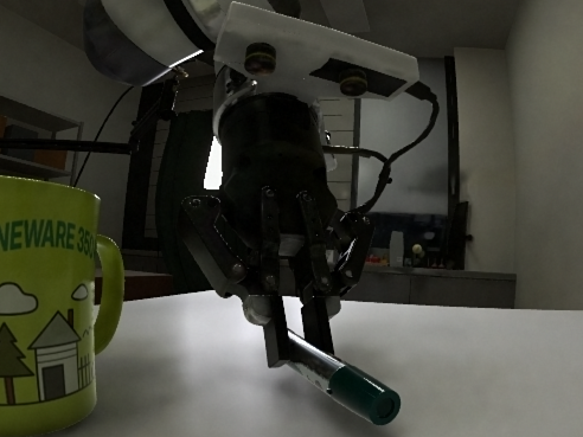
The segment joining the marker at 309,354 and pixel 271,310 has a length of 0.035 meters.
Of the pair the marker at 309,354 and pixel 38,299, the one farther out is the marker at 309,354.
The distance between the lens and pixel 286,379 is 0.216 meters.
